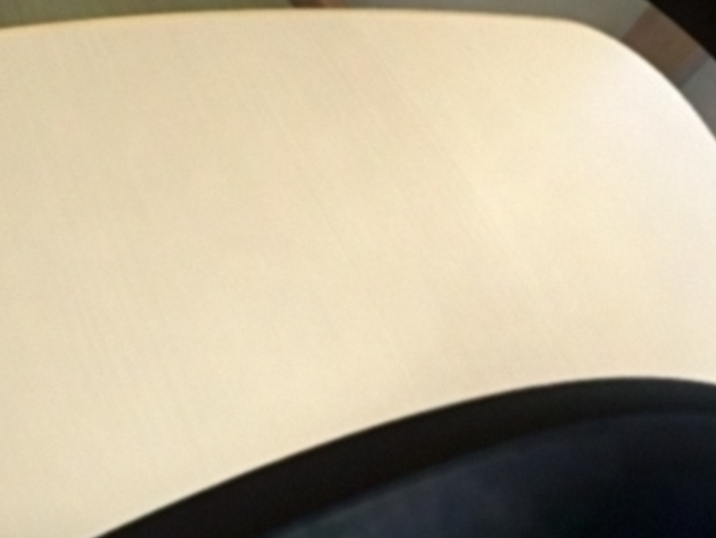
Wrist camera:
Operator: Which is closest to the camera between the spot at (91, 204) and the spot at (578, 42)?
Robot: the spot at (91, 204)
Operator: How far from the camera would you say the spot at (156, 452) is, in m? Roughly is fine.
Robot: 0.10 m
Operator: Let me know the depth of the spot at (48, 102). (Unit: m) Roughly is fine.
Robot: 0.13 m
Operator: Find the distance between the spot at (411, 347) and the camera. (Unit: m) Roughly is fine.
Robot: 0.14 m
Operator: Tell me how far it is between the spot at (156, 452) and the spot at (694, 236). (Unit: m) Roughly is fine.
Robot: 0.18 m
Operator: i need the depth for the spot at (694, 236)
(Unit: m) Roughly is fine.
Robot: 0.21 m
